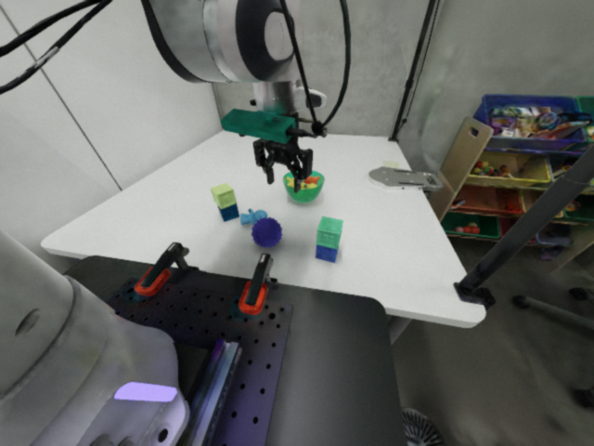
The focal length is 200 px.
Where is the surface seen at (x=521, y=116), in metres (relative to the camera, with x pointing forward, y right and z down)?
(1.004, 1.124, -0.533)

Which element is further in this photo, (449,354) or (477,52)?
(477,52)

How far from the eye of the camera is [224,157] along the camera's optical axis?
1.08 m

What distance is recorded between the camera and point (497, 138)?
975mm

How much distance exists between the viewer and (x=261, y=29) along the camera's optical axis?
223mm

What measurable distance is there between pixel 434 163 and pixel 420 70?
2.170 feet

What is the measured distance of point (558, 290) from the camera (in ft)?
4.18

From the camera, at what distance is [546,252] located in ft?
4.50

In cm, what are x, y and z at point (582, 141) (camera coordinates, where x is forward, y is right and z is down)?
(91.5, 130.4, -37.1)

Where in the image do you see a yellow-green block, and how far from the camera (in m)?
(222,198), 0.613 m

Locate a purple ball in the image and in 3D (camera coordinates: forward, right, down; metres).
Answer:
(273, 230), at (0.523, -0.062, 0.021)

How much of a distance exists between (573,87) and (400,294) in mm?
1688

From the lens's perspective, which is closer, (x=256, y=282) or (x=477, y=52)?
(x=256, y=282)

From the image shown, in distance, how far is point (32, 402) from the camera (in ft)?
0.36

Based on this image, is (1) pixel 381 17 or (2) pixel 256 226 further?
(1) pixel 381 17

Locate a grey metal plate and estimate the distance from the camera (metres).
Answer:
(402,179), 0.831 metres

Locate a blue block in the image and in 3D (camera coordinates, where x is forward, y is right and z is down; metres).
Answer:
(320, 252), at (0.524, 0.062, 0.077)

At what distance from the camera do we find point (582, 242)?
1.21 meters

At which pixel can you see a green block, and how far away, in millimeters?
(334, 225), 484 millimeters

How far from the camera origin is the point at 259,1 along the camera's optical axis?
214 millimetres

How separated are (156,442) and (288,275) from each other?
346 millimetres

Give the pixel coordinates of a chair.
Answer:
(558,311)

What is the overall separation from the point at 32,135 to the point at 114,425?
0.84m
